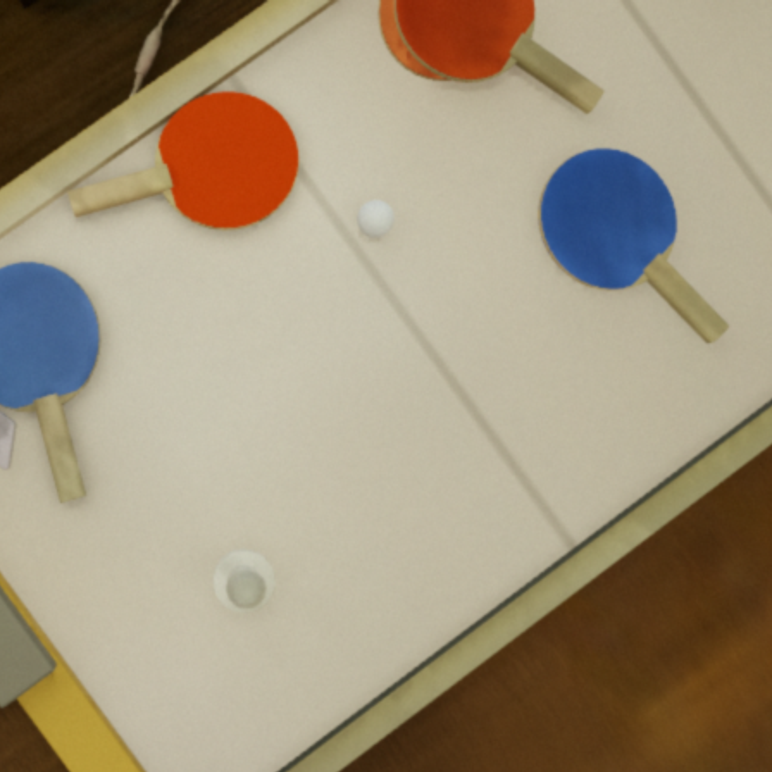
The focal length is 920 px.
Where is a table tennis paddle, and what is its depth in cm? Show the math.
Pixel: (202, 162)
Edges: (180, 213), (190, 102)
Apparent span = √((190 - 180)² + (213 - 102)²) = 111 px
Physical span ≈ 12.2 cm
Distance from the camera = focal length · physical span / apparent span = 920 · 12.2 / 111 = 101.1 cm
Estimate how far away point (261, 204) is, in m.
1.000
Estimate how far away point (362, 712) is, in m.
0.994
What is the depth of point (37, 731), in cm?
173.8
